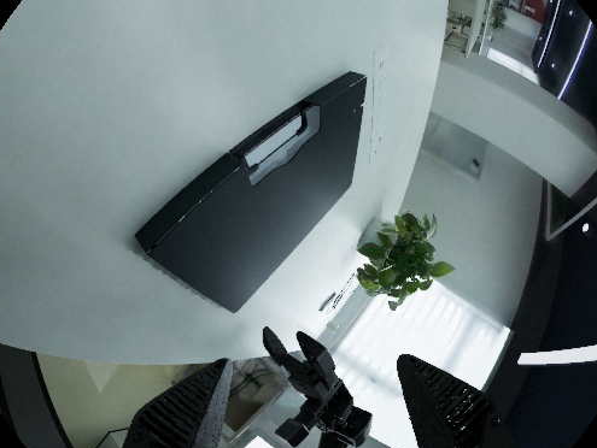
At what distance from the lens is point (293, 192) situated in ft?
0.978

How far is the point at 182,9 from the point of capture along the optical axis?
0.340 ft

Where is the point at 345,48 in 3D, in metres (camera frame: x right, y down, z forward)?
(0.061, -0.228, 0.257)

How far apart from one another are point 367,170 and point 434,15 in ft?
1.705

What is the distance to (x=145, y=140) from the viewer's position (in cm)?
14.3

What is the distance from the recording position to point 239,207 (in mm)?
227

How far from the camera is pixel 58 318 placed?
12.8cm

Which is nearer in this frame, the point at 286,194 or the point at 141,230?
the point at 141,230

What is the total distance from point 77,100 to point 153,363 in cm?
33.8

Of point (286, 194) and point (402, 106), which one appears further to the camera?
point (402, 106)

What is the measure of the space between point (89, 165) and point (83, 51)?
0.244 ft

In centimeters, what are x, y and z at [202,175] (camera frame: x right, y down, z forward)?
(-8.3, -4.2, 19.7)

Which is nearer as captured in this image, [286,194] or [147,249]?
[147,249]

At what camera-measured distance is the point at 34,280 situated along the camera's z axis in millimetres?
102

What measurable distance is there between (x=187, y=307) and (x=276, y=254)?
151 mm

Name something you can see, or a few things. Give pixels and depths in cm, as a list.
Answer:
- green plant (386,239): 82.9 cm
- paper folder (227,258): 25.7 cm

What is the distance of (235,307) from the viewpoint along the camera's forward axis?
347mm

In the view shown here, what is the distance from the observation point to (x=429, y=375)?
8.1 cm
